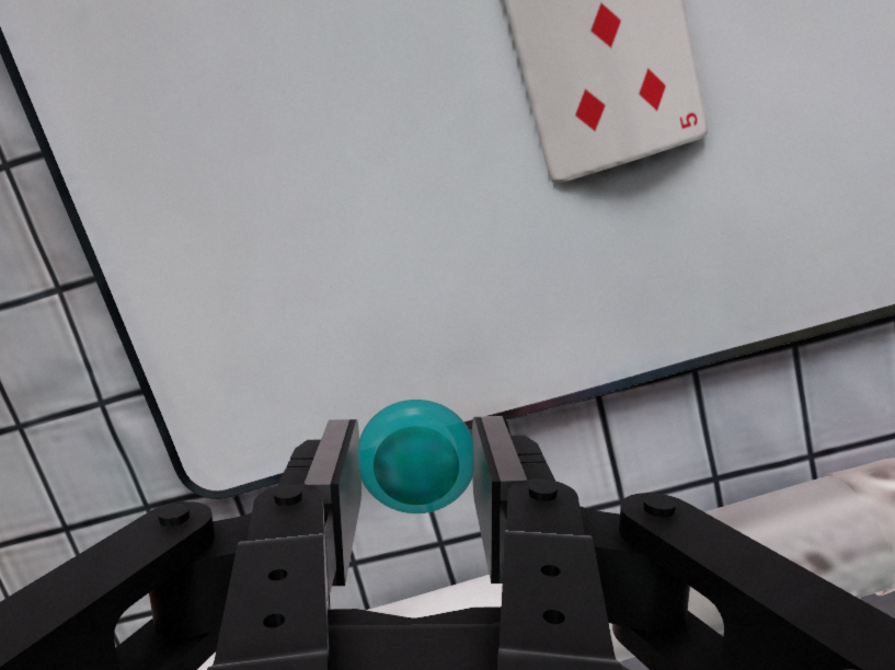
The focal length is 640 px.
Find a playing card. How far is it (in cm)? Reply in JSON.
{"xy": [623, 71], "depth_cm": 20.9}
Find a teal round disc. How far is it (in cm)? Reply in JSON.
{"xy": [437, 458], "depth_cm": 15.0}
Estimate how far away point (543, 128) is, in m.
0.219
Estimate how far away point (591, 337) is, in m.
0.238
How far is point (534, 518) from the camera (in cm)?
10.4
